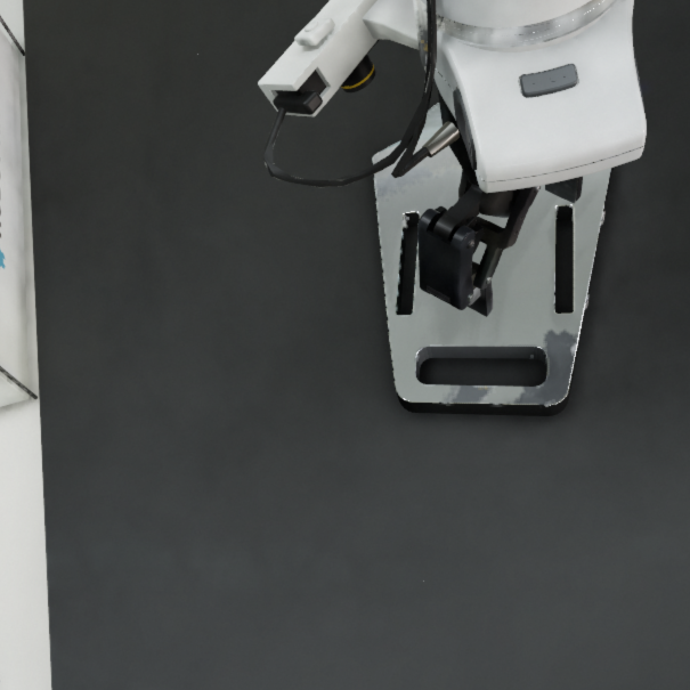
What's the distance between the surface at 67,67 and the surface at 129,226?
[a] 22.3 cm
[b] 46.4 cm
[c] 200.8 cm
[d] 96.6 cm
a
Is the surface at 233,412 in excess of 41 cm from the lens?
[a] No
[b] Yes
b
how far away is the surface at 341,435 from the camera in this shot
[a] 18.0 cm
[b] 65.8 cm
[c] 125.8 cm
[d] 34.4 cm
b
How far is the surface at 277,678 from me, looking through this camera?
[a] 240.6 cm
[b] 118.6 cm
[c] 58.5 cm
c
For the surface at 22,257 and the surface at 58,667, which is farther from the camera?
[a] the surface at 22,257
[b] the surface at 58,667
a
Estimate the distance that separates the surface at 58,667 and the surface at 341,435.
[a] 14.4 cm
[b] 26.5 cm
b
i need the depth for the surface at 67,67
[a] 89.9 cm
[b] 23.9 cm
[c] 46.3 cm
a
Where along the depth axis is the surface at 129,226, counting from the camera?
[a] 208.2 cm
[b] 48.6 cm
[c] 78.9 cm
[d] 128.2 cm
c
